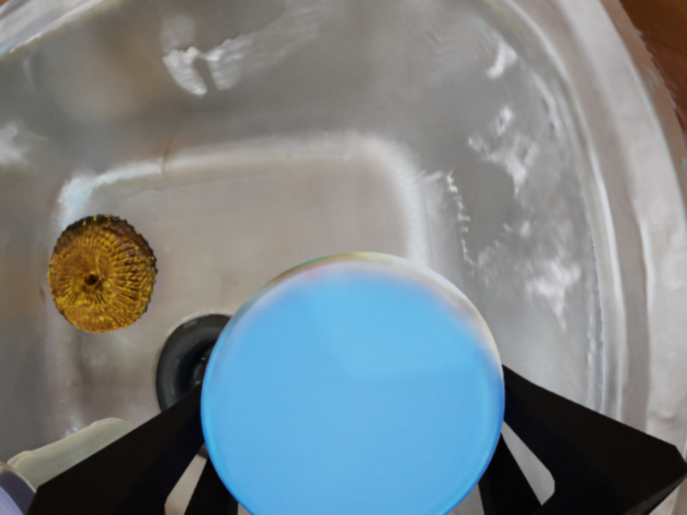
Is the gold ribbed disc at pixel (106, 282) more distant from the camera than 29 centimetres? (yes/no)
No.
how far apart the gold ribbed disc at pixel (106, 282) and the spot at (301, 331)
The direct distance between the gold ribbed disc at pixel (106, 282) and the spot at (301, 331) works out to 21 centimetres.
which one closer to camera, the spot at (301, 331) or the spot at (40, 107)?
Between the spot at (301, 331) and the spot at (40, 107), the one closer to the camera is the spot at (301, 331).
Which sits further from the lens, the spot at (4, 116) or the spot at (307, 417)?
For the spot at (307, 417) versus the spot at (4, 116), the deeper object is the spot at (4, 116).
